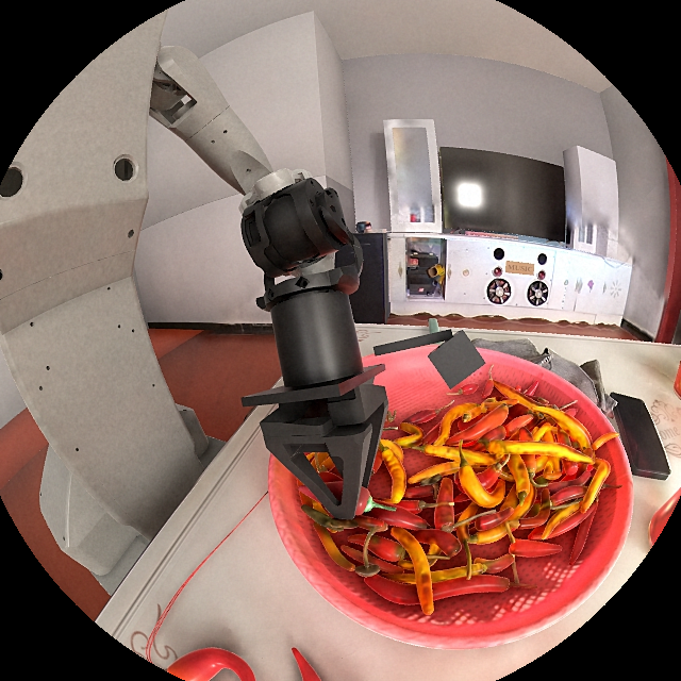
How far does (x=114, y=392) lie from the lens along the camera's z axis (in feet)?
0.687

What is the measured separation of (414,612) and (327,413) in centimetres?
16.9

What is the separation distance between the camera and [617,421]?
193mm

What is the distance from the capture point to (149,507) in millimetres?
229

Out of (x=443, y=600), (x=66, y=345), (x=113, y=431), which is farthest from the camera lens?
(x=113, y=431)

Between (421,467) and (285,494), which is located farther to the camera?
(421,467)

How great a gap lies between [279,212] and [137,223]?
0.175 m

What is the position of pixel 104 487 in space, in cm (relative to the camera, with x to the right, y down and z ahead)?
(-27.1, 17.0, 17.2)

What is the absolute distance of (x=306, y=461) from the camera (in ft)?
0.521

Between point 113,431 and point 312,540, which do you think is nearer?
point 312,540

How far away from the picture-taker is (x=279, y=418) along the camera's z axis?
0.150 m

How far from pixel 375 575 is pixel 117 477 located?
11.72 inches

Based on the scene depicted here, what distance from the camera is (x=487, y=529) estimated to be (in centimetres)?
13.1

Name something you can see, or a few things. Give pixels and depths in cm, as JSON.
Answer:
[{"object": "orange chili", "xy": [415, 551], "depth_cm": 12.8}, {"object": "red chili", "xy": [439, 586], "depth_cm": 10.1}]

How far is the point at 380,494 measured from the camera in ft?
0.653

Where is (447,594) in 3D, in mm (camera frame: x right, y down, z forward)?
(68, 161, 96)

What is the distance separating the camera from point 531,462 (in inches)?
6.53

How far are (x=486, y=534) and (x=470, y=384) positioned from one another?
21.3 centimetres
